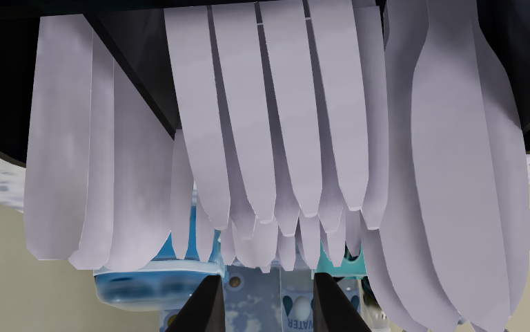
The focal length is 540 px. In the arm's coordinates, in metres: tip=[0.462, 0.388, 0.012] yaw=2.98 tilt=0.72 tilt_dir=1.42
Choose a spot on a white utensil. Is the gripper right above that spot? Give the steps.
White utensil: at (457, 208)
Going straight down, the gripper lands at: (263, 119)
Gap right in the picture: about 0.047 m
Gap up in the picture: about -0.017 m
Picture right, in the arm's axes = (cos(yaw), sin(yaw)) = (cos(2.98), sin(2.98)) = (-0.987, 0.161)
Picture up, in the arm's axes = (-sin(yaw), cos(yaw)) = (-0.161, -0.987)
Move = gap right * picture right + gap up * picture up = 0.047 * (-0.987, 0.161) + (-0.017) * (-0.161, -0.987) = (-0.044, 0.024) m
New position = tip + move = (0.462, 0.388) + (-0.044, 0.024) = (0.418, 0.412) m
Length of the move = sqrt((-0.044)^2 + 0.024^2) = 0.050 m
Lined up (within 0.02 m)? 0.050 >= 0.02, so no
